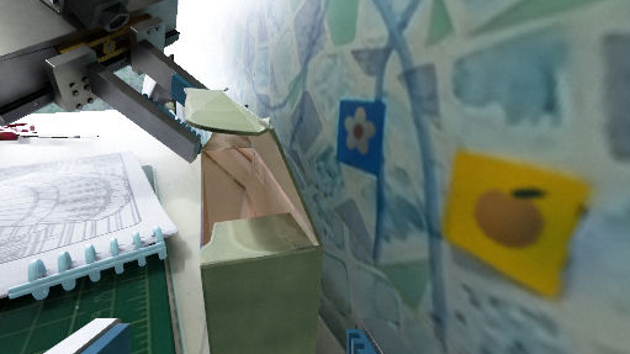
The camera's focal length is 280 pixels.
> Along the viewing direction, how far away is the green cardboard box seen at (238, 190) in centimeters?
15.6 centimetres
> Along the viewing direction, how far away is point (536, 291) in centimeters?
5.8 centimetres
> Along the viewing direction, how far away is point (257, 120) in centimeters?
6.2 centimetres
